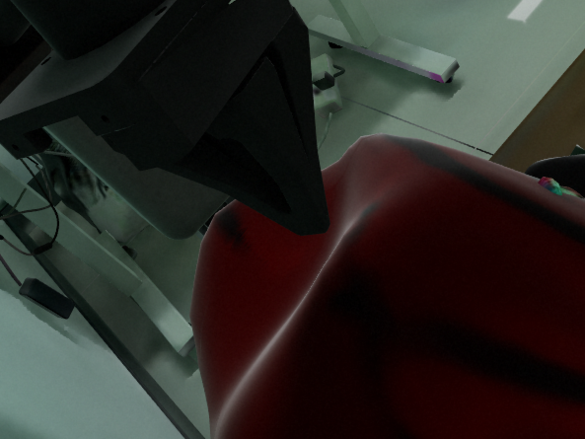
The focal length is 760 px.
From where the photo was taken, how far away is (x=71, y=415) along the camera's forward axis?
1078 millimetres

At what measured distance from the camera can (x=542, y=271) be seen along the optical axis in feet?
1.003

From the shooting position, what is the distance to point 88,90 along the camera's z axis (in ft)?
0.618

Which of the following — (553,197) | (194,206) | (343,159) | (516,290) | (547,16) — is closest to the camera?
(516,290)

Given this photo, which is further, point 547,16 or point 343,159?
point 547,16

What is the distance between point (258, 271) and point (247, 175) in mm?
167

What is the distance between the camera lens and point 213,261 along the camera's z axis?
1.536ft

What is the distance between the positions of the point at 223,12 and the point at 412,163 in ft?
0.549

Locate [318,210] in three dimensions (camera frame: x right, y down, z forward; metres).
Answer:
(0.009, -0.003, 0.267)

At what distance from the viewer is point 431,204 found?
317mm

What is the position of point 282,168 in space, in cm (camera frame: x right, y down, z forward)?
(-0.3, -1.6, 24.5)

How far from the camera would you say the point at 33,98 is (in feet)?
0.702

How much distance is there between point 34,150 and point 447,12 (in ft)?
6.718

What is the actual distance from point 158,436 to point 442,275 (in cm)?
117.1

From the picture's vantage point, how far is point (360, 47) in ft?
6.880

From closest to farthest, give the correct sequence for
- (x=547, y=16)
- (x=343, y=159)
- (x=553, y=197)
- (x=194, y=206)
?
(x=553, y=197)
(x=343, y=159)
(x=194, y=206)
(x=547, y=16)

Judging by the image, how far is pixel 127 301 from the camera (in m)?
2.091

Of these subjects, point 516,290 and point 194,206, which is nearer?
point 516,290

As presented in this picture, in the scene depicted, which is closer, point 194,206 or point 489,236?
point 489,236

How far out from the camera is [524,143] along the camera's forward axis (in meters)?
0.680

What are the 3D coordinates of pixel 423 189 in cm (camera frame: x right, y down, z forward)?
(5.7, -1.3, 32.9)

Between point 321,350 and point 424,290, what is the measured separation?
0.045 m

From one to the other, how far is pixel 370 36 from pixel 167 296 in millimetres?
880
